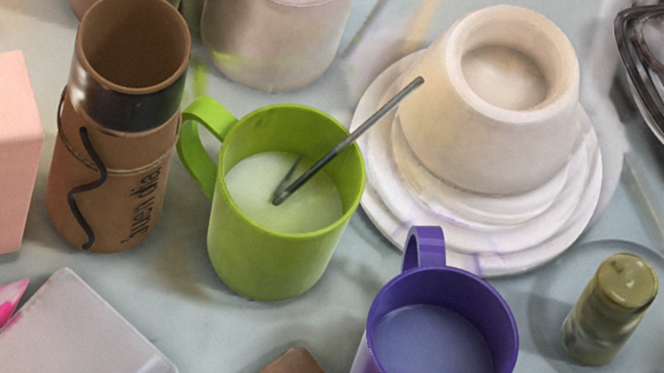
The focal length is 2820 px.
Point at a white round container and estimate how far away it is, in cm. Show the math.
Position in the image: (494, 133)
Opposite edges: (484, 194), (493, 4)
Size in the image = sqrt((493 - 484)^2 + (194 - 4)^2) = 190 px
Physical size: about 11.3 cm
Distance = focal length * physical size / size in the image = 2820 * 11.3 / 190 = 167.7 cm
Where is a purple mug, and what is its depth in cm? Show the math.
Position in the image: (428, 354)
Opposite edges: (368, 313), (512, 313)
Size in the image = 512 - 368 = 144 px
Physical size: about 8.1 cm
Distance = focal length * physical size / size in the image = 2820 * 8.1 / 144 = 158.6 cm
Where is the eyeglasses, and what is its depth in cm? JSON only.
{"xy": [653, 12], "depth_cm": 173.4}
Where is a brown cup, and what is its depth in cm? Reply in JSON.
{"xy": [141, 87], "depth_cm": 160.6}
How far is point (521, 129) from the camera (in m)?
1.628
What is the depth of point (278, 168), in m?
1.649
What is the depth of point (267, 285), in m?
1.638
